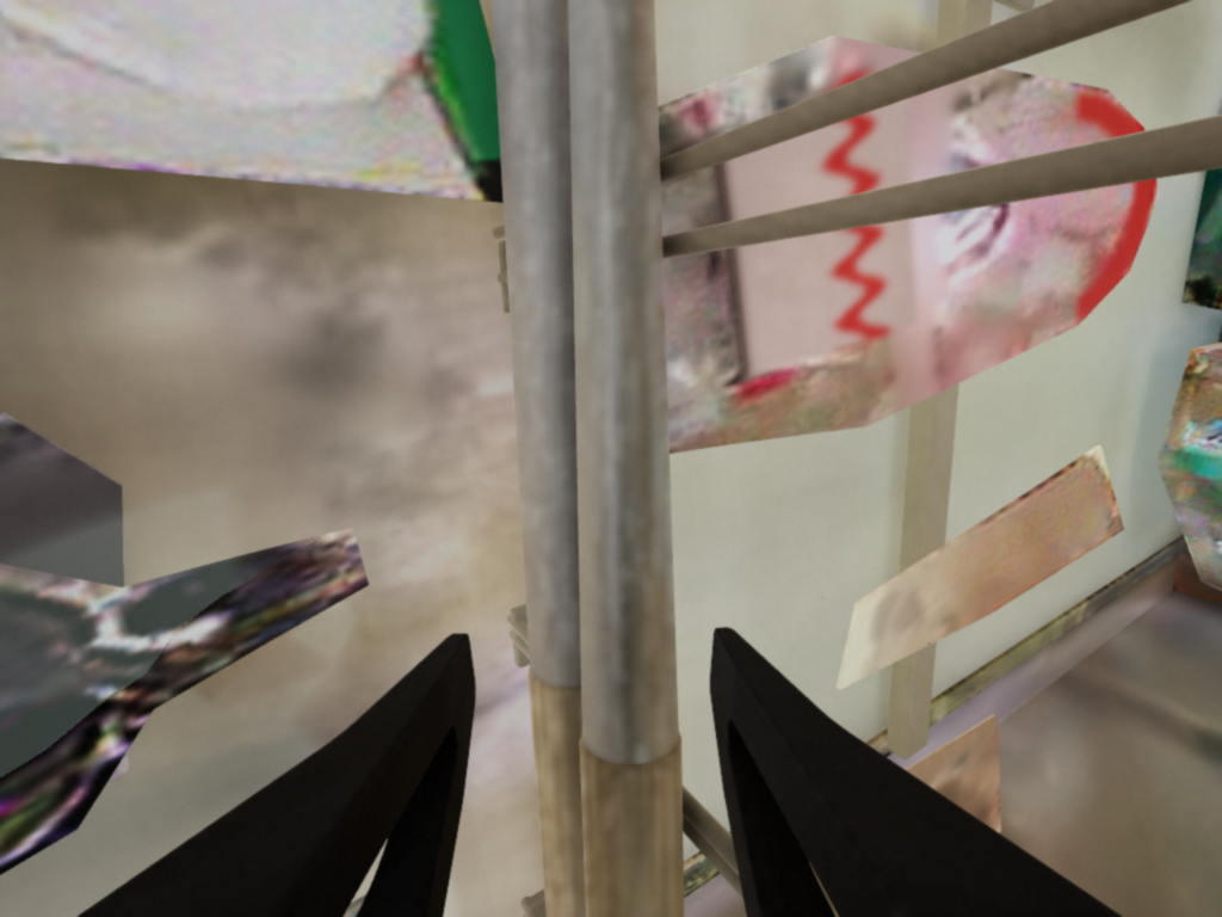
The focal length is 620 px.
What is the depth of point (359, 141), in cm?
13.2
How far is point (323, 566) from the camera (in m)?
0.11
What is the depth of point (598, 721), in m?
0.13
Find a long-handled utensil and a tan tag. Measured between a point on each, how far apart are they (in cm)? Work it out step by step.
Long-handled utensil: at (610, 191), depth ≈ 11.6 cm
Tan tag: at (1085, 517), depth ≈ 25.0 cm
Difference in the image plane ≈ 20.5 cm
Depth difference = 25.0 − 11.6 = 13.4 cm
Straight-line distance = √(difference in the image plane² + depth difference²) = √(20.5² + 13.4²) = 24.5 cm
